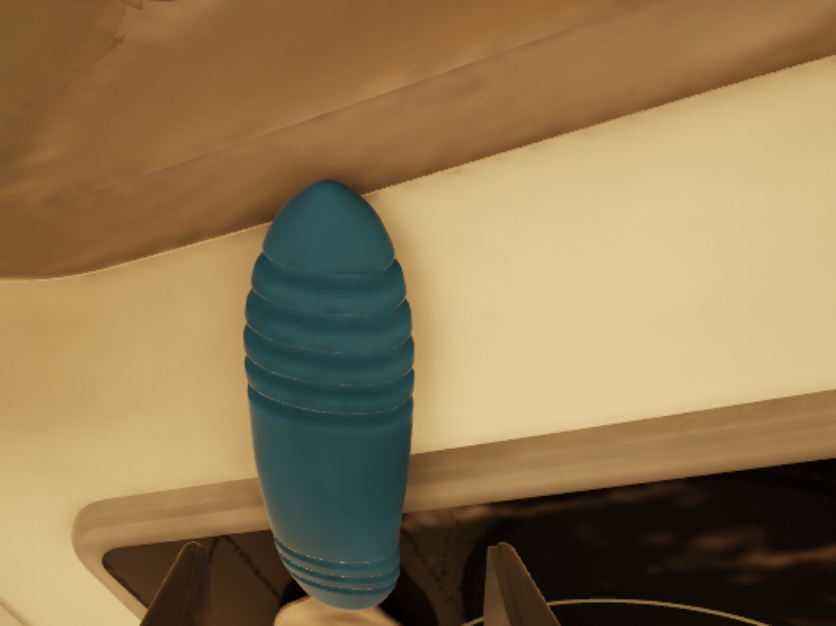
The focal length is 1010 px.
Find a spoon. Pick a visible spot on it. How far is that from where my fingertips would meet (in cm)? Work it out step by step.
Where the fingertips would meet: at (347, 582), depth: about 12.9 cm
Spoon: at (319, 292), depth: about 12.1 cm
Ahead = object depth - fingertip depth = 12.1 - 12.9 = -0.8 cm
Right of the fingertips: about -0.3 cm
Down from the fingertips: about -3.7 cm
Distance = sqrt(ahead^2 + right^2 + down^2) = sqrt((-0.8)^2 + (-0.3)^2 + (-3.7)^2) = 3.8 cm
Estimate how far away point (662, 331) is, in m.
0.134
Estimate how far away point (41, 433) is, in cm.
18.0
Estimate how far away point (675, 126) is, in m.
0.113
